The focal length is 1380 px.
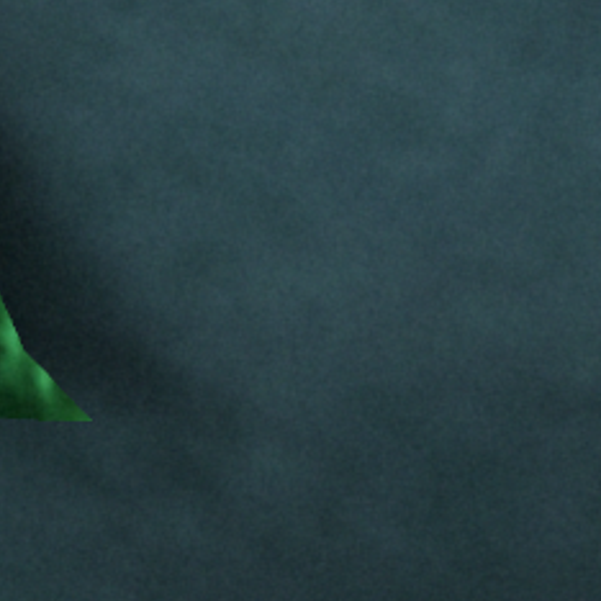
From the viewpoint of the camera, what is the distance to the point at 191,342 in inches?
6.89

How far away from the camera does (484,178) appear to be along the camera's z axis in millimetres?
170

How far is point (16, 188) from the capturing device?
173 mm

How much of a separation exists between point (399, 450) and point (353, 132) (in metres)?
0.04

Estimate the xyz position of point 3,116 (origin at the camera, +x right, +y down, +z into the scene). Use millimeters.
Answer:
(-37, -23, 171)

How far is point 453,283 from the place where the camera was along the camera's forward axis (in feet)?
0.56

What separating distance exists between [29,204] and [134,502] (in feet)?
0.13

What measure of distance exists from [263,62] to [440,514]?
61 millimetres

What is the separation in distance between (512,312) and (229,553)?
47mm

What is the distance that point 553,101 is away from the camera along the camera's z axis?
168 mm

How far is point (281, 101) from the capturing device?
0.555ft

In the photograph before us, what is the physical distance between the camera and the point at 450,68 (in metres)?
0.17

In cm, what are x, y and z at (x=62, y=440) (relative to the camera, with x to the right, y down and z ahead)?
(-3.1, 1.8, 17.8)

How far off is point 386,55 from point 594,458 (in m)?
0.06

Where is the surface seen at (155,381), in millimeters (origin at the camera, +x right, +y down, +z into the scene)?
(-18, 10, 176)

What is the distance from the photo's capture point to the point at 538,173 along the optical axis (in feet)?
0.56

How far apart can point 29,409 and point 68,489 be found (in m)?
0.05

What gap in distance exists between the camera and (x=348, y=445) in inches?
6.95
